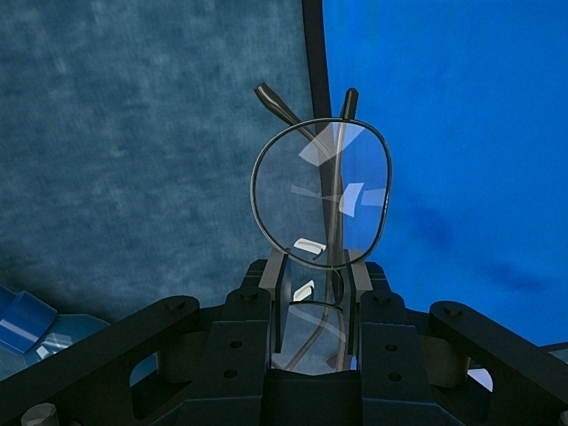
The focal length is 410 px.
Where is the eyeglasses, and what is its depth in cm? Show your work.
Pixel: (300, 195)
Opposite edges: (259, 227), (382, 231)
Size in pixels = sqrt((382 - 259)^2 + (231 - 227)^2) = 123 px
Physical size: about 4.4 cm
Depth = focal length * physical size / size in pixels = 410 * 4.4 / 123 = 14.7 cm
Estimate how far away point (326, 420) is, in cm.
7.1
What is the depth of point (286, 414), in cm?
7.2
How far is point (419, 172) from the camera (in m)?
0.23
